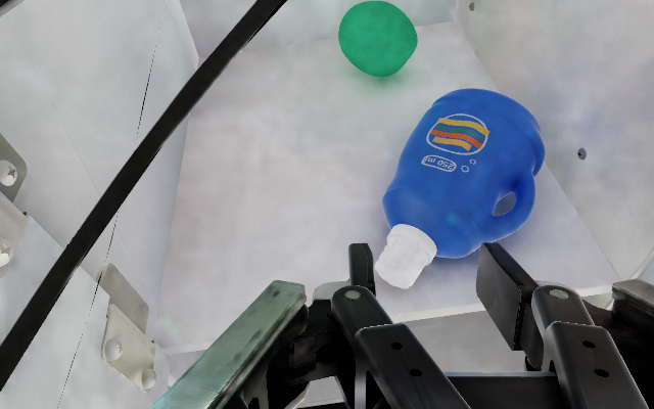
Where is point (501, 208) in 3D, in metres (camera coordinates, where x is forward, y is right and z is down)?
(0.258, 0.102, 0.002)

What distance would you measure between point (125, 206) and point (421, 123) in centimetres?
16.7

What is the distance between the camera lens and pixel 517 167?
9.10 inches

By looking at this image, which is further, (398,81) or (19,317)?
(398,81)

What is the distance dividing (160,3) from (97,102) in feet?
0.492

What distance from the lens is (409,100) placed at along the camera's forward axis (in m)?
0.333

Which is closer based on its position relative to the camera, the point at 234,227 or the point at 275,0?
the point at 275,0

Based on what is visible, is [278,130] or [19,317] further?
[278,130]

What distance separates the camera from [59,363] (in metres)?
0.138

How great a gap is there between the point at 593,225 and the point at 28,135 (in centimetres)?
26.3

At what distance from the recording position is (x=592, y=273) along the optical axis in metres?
0.225

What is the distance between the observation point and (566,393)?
3.27 inches

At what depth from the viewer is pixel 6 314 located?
12.0 centimetres

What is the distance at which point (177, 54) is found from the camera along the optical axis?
13.28 inches

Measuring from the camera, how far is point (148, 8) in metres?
0.288

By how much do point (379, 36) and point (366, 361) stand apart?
0.262 metres

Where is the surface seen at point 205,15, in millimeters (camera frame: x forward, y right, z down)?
(376, -104, -161)
